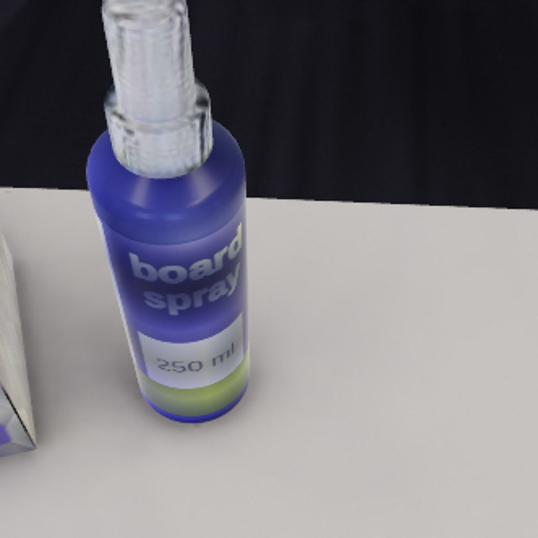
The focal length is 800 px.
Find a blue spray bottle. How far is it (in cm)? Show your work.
Pixel: (183, 239)
Endpoints: (97, 218), (246, 181)
Apparent span = √((246 - 97)² + (218 - 181)²) = 154 px
Physical span ≈ 4.8 cm
Distance = focal length × physical span / apparent span = 800 × 4.8 / 154 = 24.9 cm
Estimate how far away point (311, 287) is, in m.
0.397
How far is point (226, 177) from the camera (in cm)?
24.5
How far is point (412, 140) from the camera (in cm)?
154.4
